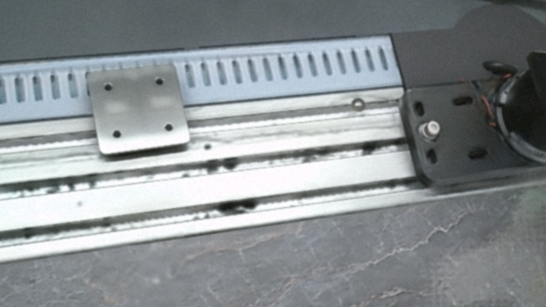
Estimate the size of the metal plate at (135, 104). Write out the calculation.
True span ≈ 5.8 cm
Opposite edges: (92, 114), (183, 102)
Apparent span = √((183 - 92)² + (114 - 102)²) = 92 px
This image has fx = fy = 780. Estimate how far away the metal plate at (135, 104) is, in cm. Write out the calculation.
Distance from the camera = focal length × true span / apparent span = 780 × 5.8 / 92 = 49.2 cm
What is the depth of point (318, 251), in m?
0.516
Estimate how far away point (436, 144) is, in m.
0.540
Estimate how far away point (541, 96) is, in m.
0.491
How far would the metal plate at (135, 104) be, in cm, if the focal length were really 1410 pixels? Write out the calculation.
Distance from the camera = focal length × true span / apparent span = 1410 × 5.8 / 92 = 88.9 cm
